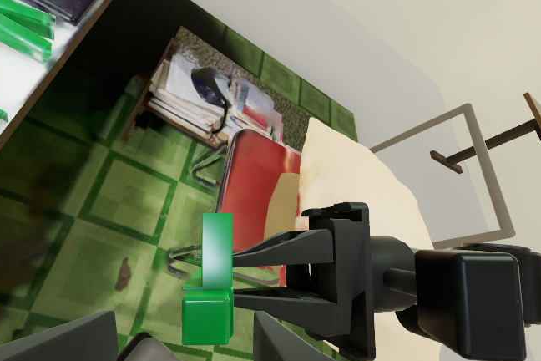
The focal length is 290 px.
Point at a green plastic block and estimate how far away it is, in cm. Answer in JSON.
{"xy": [213, 312], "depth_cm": 9.4}
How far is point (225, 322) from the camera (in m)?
0.094
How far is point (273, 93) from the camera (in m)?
1.301
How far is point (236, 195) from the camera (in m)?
0.748
